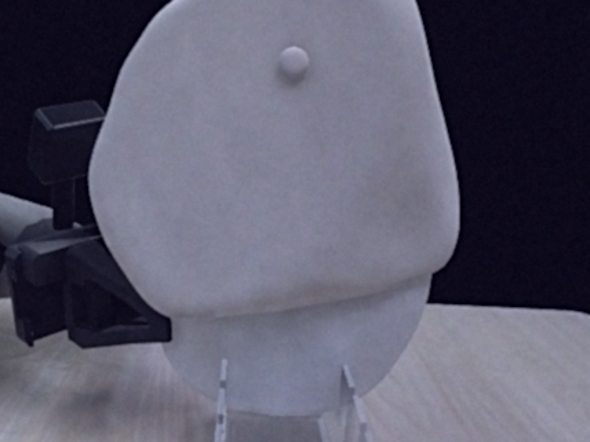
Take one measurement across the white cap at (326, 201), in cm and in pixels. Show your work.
Physical size: about 19.5 cm
Edges: (92, 201), (458, 201)
Size in the image = 458 - 92 = 366 px
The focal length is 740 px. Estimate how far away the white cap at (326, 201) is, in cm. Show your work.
Distance from the camera = focal length * physical size / size in the image = 740 * 19.5 / 366 = 39.4 cm
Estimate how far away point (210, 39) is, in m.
0.365
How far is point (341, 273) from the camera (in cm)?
37.3
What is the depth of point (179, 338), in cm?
41.2
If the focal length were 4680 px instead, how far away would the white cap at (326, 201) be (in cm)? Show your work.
Distance from the camera = focal length * physical size / size in the image = 4680 * 19.5 / 366 = 249.3 cm
